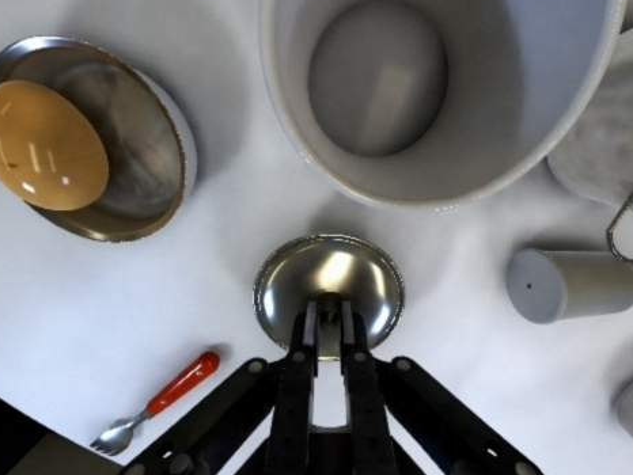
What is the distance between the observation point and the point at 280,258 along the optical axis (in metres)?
0.166

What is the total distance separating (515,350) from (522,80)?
0.215 metres

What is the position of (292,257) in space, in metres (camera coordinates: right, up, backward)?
(-0.012, -0.012, -0.163)

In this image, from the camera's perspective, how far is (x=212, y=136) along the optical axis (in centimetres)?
16.8

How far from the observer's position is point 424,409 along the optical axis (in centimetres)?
10.3

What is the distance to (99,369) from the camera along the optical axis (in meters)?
0.247

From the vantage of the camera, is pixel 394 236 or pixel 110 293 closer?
pixel 394 236

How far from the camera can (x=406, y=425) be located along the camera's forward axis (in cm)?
11.4

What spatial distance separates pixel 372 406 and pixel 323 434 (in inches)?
0.74

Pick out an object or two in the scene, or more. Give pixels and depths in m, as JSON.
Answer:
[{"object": "fork", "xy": [110, 437], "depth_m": 0.266}]

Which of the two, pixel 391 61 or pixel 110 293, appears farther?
pixel 110 293

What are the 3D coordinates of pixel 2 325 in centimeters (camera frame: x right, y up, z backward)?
(-24.5, -7.0, -23.3)

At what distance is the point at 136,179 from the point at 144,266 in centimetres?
6.3

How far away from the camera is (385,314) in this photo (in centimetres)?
17.3

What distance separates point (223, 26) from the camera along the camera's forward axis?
0.481ft

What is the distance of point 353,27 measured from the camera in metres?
0.138

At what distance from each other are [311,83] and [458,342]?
213 millimetres
